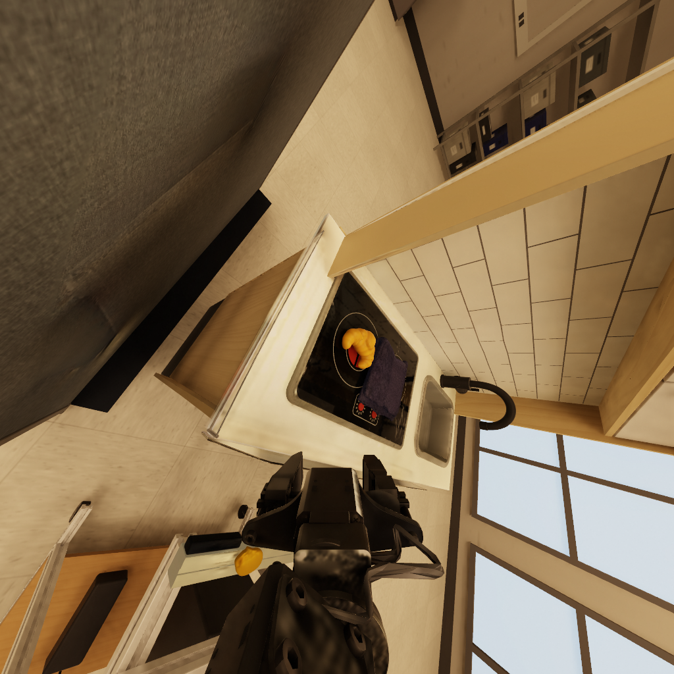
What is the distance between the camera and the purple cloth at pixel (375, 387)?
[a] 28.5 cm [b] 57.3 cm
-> a
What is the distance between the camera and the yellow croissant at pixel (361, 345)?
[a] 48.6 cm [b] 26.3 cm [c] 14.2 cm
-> b
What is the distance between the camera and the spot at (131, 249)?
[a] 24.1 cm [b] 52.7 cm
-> a
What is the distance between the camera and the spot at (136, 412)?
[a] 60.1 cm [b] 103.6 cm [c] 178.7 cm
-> a
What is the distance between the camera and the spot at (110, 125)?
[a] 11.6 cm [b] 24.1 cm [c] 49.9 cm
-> a
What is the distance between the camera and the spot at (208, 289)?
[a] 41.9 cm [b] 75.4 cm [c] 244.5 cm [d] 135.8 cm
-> b
